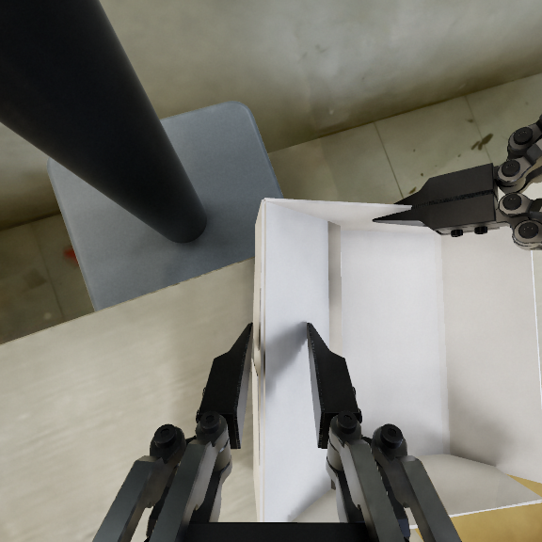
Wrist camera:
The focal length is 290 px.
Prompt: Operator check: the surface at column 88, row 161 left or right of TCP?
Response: Horizontally, the surface at column 88, row 161 is offset from the gripper to the left.

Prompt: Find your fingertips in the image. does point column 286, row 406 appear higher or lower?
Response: Point column 286, row 406 is lower in the image.

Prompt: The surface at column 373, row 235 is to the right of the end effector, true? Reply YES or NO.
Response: YES

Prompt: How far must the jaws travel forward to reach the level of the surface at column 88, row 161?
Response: Depth-wise, along the approach, the surface at column 88, row 161 lies in front of the fingers by 7.6 inches.

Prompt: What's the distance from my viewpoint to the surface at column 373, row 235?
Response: The range from the camera to the surface at column 373, row 235 is 8.0 inches.

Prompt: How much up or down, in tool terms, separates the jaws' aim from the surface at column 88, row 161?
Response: The TCP, moving up or down in the tool frame to center on the surface at column 88, row 161, needs to go 2.4 inches up.

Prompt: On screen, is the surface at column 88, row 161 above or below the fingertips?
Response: The surface at column 88, row 161 appears above the fingertips in the photo.

